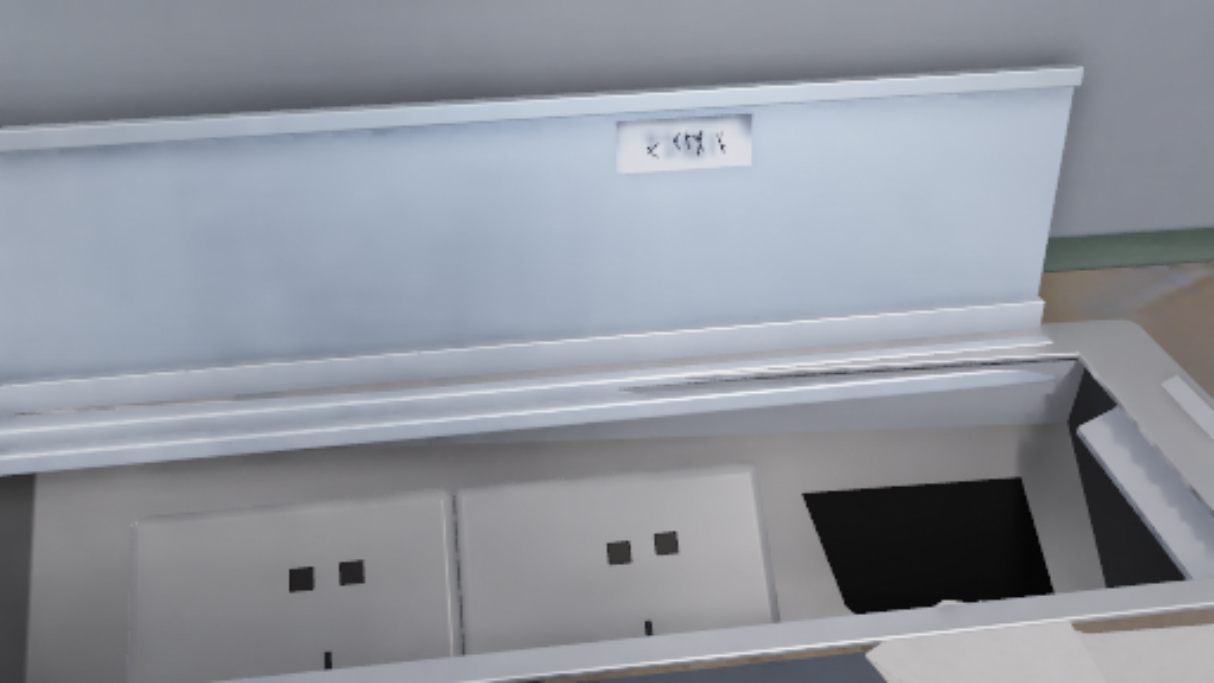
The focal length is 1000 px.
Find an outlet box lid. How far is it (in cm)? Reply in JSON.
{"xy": [873, 162], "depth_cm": 26.9}
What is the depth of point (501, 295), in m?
0.274
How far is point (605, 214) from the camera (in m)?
0.267
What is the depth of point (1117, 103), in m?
0.279
